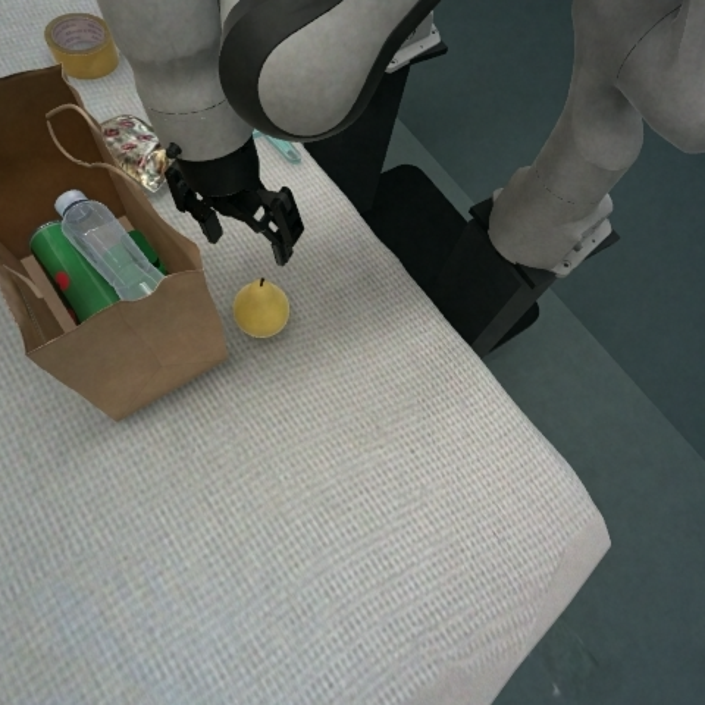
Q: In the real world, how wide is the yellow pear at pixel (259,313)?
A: 72 mm.
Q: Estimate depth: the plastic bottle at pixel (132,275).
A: 626 mm.
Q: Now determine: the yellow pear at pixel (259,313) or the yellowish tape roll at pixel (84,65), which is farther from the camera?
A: The yellowish tape roll.
